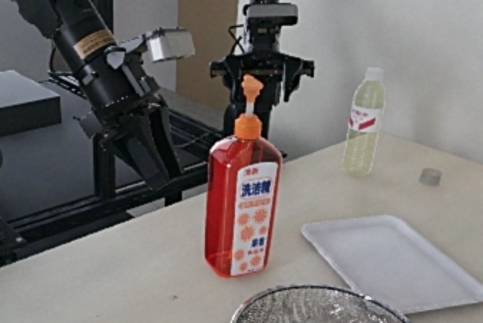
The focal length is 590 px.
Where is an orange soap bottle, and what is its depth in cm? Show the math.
Location: (250, 175)
Edges: (232, 276), (254, 79)
Apparent size = sqrt((254 - 232)^2 + (276 - 79)^2) = 198 px
True size: about 28.8 cm
Depth = focal length * true size / apparent size = 590 * 28.8 / 198 = 85.8 cm
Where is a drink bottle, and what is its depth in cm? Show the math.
Location: (369, 121)
Edges: (354, 176), (376, 67)
Apparent size = sqrt((376 - 354)^2 + (176 - 67)^2) = 111 px
True size: about 21.8 cm
Depth = focal length * true size / apparent size = 590 * 21.8 / 111 = 115.9 cm
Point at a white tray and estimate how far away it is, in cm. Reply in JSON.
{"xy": [390, 256], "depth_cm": 95.5}
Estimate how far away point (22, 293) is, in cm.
85.5
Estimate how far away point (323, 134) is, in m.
1.604
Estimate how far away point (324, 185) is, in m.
1.184
